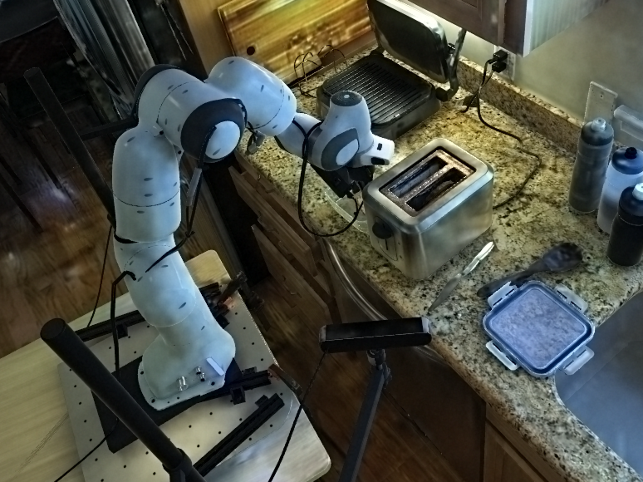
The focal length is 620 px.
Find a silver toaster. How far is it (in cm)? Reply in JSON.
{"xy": [422, 232], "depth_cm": 126.7}
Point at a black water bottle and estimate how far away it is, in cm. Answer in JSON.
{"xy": [635, 226], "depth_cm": 124.0}
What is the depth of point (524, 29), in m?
1.11
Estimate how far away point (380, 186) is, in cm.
135.9
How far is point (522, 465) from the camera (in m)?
1.33
